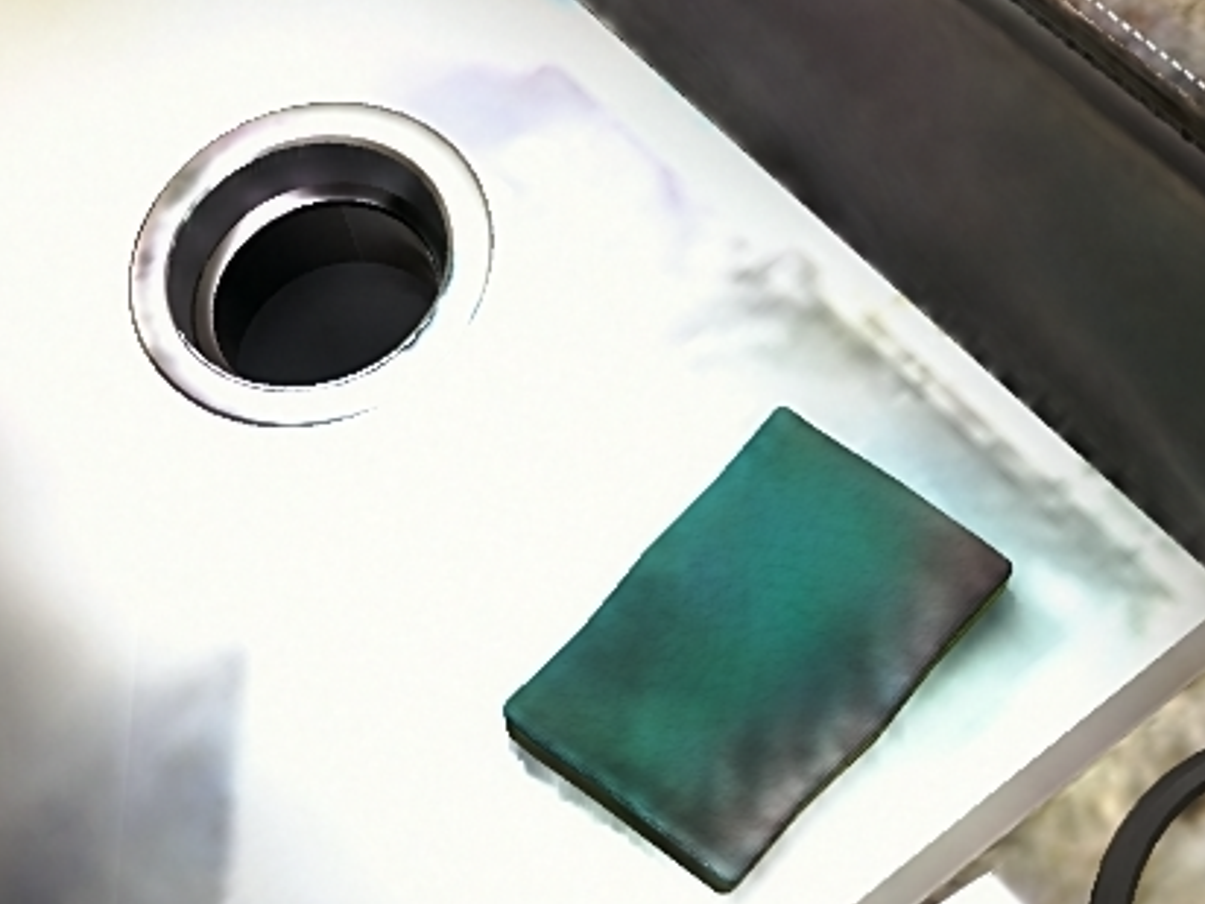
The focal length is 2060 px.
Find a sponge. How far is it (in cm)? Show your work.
Pixel: (835, 545)
Endpoints: (608, 811), (907, 485)
Size in the image = sqrt((907 - 608)**2 + (811 - 485)**2) = 442 px
Physical size ~ 11.4 cm
Depth = focal length * physical size / size in the image = 2060 * 11.4 / 442 = 53.1 cm
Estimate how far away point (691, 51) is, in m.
0.60
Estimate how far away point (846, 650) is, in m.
0.52
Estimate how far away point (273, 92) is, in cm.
64.3
